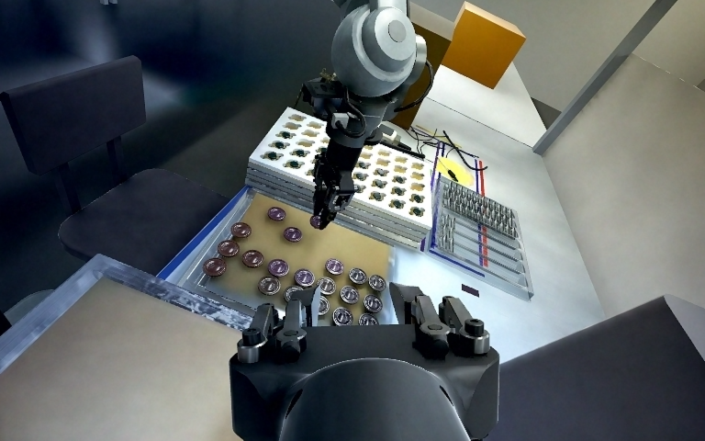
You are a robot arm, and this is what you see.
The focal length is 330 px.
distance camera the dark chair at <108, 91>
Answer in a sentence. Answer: From the viewpoint of this photo, the dark chair at <108, 91> is 72.7 cm away.
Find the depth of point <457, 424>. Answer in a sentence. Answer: From the look of it, point <457, 424> is 7.2 cm from the camera.
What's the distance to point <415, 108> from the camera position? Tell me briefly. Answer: The range from the camera to point <415, 108> is 109.5 cm.
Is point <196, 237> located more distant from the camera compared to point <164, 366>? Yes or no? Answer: Yes
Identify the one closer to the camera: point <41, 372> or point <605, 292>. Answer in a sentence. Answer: Weighing point <41, 372> against point <605, 292> for camera distance, the nearer is point <41, 372>.
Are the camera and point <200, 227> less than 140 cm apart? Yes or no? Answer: Yes
